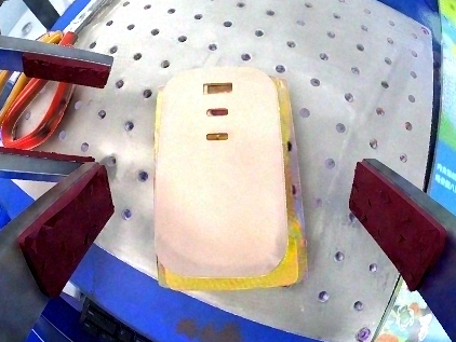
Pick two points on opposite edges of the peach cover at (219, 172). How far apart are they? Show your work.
Actual span ≈ 5.2 cm
Opposite edges: (155, 172), (283, 172)
Span in pixels = 283 - 155 = 128 px
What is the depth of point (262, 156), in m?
0.101
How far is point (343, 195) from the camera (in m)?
0.137
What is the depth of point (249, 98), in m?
0.107
